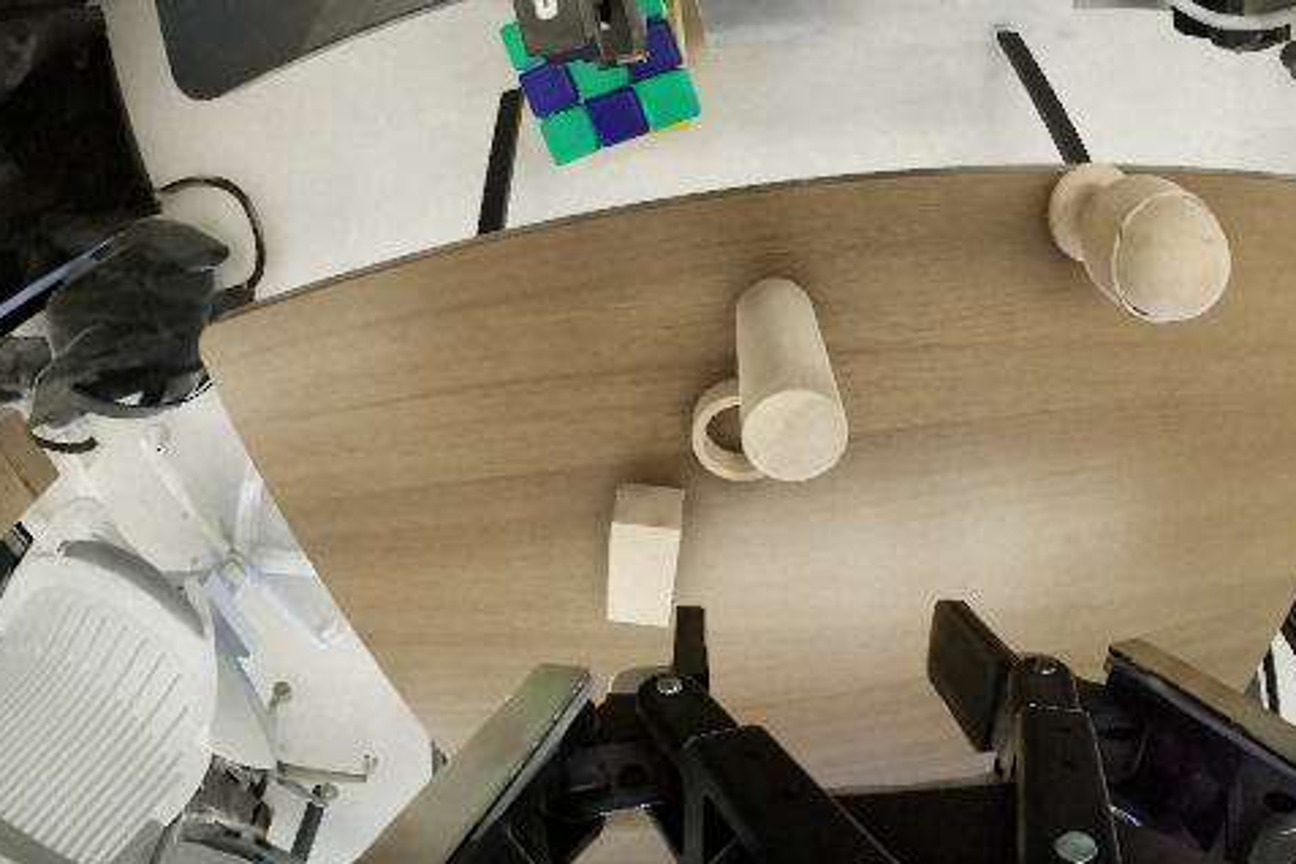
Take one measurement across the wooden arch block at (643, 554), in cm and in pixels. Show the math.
Actual size ≈ 2.9 cm
Opposite edges: (608, 550), (676, 558)
Size in the image = √((676 - 608)² + (558 - 550)²) = 68 px
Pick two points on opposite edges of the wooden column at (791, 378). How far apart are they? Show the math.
Actual size ≈ 2.7 cm
Opposite edges: (739, 382), (833, 375)
Size in the image = √((833 - 739)² + (382 - 375)²) = 94 px
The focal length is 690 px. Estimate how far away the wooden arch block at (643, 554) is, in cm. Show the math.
Distance from the camera = focal length × actual size / size in the image = 690 × 2.9 / 68 = 29.4 cm
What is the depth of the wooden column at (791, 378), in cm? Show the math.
Distance from the camera = focal length × actual size / size in the image = 690 × 2.7 / 94 = 19.8 cm
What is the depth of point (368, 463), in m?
0.300
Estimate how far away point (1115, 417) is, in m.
0.285
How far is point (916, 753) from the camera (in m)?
0.444
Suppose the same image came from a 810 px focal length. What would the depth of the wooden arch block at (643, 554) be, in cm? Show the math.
Distance from the camera = focal length × actual size / size in the image = 810 × 2.9 / 68 = 34.5 cm
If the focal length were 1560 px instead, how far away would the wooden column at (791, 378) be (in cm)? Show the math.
Distance from the camera = focal length × actual size / size in the image = 1560 × 2.7 / 94 = 44.8 cm
